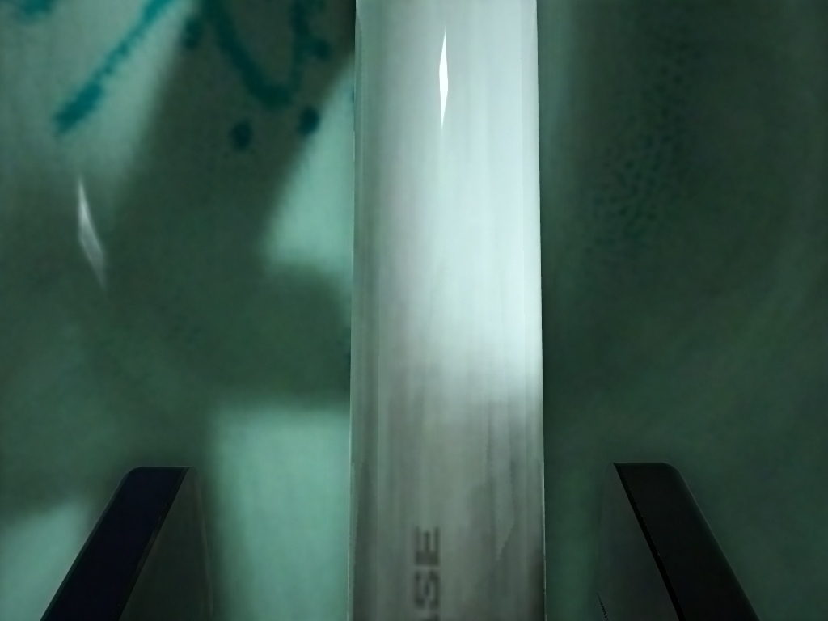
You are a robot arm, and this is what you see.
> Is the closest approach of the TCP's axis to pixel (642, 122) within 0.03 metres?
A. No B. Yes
A
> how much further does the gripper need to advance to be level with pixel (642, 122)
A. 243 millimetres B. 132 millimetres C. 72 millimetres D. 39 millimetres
D
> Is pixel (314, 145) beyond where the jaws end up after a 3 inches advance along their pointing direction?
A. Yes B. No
B
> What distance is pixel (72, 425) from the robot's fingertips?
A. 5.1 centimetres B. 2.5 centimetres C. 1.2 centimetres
A
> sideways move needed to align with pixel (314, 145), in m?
left 0.013 metres
